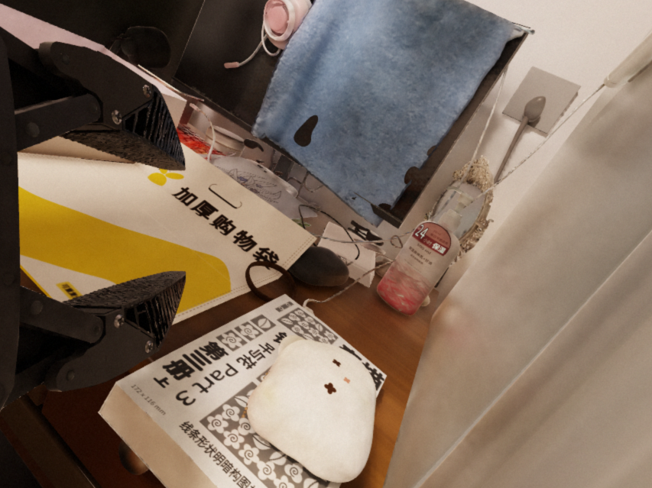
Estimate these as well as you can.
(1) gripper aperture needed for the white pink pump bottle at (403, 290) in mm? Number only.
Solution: 66
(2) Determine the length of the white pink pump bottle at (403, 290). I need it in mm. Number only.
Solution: 141
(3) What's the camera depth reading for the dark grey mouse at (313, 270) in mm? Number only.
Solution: 422
